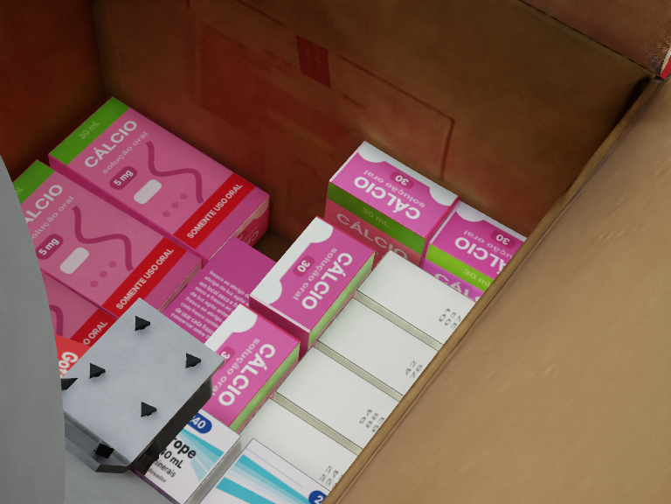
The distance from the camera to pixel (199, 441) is 51.7 cm.
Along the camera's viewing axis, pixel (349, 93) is 60.3 cm out.
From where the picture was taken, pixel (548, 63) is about 51.3 cm away.
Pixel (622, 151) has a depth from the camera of 44.6 cm.
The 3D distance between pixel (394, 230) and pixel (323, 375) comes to 8.2 cm.
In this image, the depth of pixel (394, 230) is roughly 60.5 cm.
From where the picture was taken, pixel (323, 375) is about 57.5 cm away.
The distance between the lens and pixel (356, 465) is 38.2 cm.
